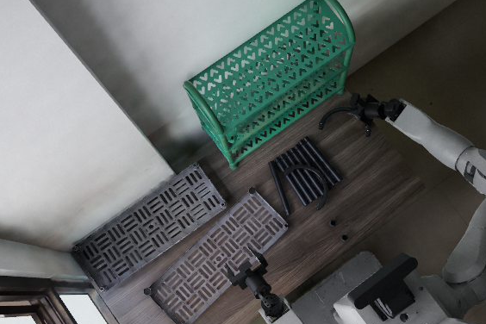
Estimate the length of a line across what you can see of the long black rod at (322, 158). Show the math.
True span ≈ 21.1 cm
Opposite edges: (305, 137), (341, 180)
Span in the image = √((341 - 305)² + (180 - 137)²) = 56 px
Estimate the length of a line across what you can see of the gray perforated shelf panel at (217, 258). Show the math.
True span ≈ 54.3 cm
Opposite edges: (163, 311), (271, 207)
Span in the image = √((271 - 163)² + (311 - 207)²) = 150 px
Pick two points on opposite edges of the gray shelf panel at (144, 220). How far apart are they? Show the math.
True span ≈ 20.7 cm
Opposite edges: (133, 204), (165, 250)
Span in the image = √((165 - 133)² + (250 - 204)²) = 56 px
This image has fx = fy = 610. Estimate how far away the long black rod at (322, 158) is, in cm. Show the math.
Depth = focal length · true span / span in the image = 610 · 21.1 / 56 = 229.8 cm
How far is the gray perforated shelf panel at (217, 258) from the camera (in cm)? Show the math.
Depth = focal length · true span / span in the image = 610 · 54.3 / 150 = 220.8 cm
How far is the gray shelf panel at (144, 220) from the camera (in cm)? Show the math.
Depth = focal length · true span / span in the image = 610 · 20.7 / 56 = 225.5 cm
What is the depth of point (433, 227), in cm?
299.2
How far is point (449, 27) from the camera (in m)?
3.143
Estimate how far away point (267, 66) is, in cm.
187.6
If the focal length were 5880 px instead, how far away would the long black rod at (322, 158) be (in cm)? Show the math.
Depth = focal length · true span / span in the image = 5880 · 21.1 / 56 = 2215.5 cm
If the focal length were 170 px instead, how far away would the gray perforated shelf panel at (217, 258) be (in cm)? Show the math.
Depth = focal length · true span / span in the image = 170 · 54.3 / 150 = 61.5 cm
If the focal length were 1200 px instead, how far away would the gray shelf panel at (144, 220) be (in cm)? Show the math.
Depth = focal length · true span / span in the image = 1200 · 20.7 / 56 = 443.6 cm
